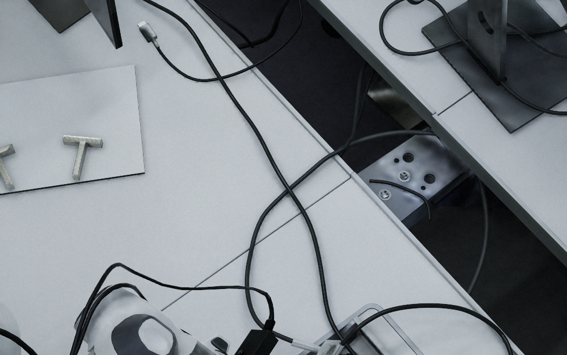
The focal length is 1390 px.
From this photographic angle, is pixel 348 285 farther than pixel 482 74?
No

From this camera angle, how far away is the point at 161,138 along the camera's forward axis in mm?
2090

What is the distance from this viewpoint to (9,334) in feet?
4.416

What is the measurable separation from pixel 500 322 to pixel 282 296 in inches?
34.16

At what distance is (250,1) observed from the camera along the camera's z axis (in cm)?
311.7

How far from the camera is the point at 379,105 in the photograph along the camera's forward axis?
7.372ft

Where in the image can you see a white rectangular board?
(79, 130)

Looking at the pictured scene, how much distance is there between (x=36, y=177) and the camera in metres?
2.065

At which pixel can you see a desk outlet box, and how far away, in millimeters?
[382, 351], 1886 millimeters

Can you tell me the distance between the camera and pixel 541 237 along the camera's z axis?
1982 mm

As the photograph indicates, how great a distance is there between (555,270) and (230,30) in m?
0.899

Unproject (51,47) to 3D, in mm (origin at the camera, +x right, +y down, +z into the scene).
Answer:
(-367, -204, 2186)

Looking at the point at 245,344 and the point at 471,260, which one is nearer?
the point at 245,344

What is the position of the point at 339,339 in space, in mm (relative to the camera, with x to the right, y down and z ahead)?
(76, 222, 1904)

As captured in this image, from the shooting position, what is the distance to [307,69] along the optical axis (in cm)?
301.7

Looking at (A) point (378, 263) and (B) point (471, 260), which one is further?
(B) point (471, 260)

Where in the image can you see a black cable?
[168,11]

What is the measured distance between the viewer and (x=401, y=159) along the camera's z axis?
6.893ft

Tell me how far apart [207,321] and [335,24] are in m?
0.544

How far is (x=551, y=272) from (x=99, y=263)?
43.03 inches
